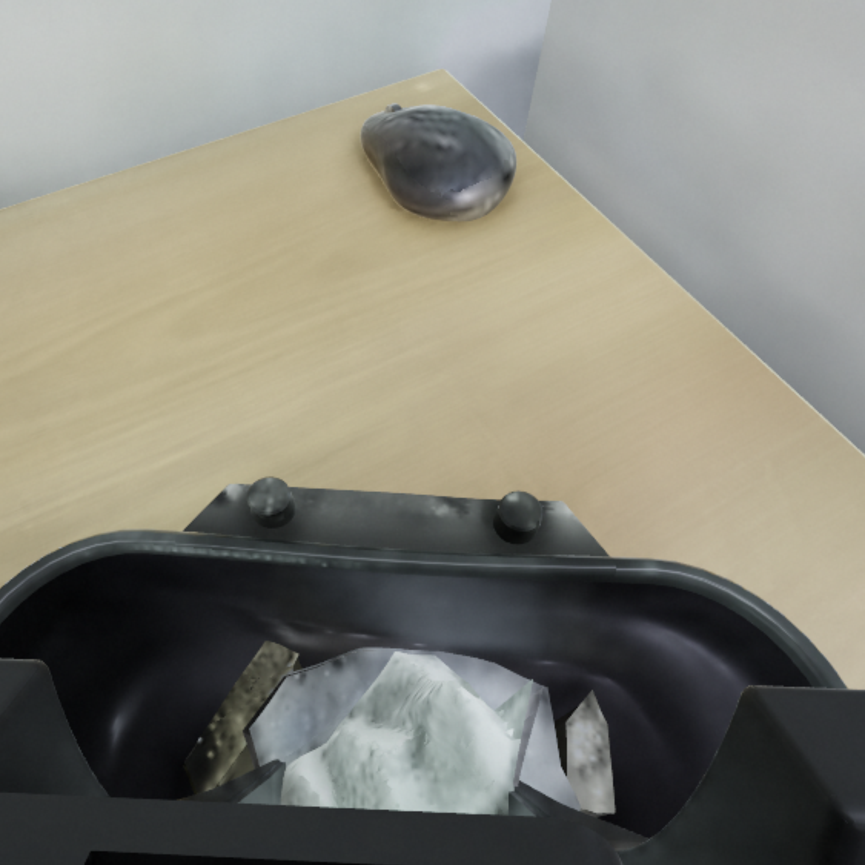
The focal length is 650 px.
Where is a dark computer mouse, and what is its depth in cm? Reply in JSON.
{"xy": [470, 177], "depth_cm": 43.2}
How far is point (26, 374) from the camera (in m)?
0.382
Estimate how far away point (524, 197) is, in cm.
46.0
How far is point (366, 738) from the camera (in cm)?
13.5
